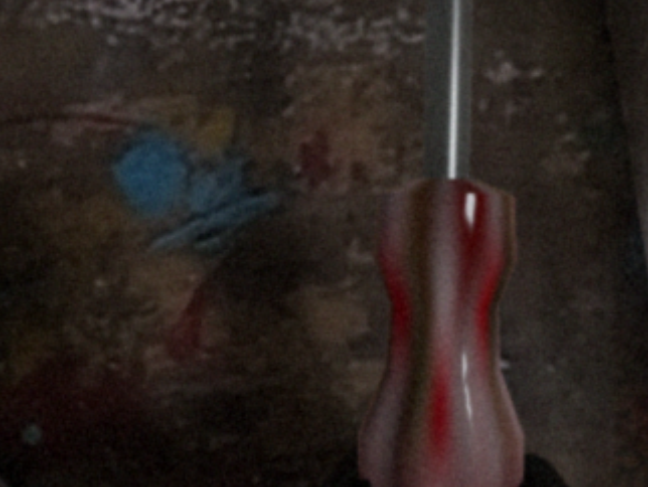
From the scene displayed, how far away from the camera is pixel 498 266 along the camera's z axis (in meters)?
0.08

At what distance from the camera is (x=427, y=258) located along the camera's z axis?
0.252 feet

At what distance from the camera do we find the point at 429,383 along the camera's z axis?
79 mm

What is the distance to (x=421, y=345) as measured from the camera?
0.08 meters

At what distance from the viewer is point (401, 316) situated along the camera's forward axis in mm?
82

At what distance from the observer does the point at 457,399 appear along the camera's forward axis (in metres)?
0.08

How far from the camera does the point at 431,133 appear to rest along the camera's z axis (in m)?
0.08

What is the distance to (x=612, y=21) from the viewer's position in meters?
0.12
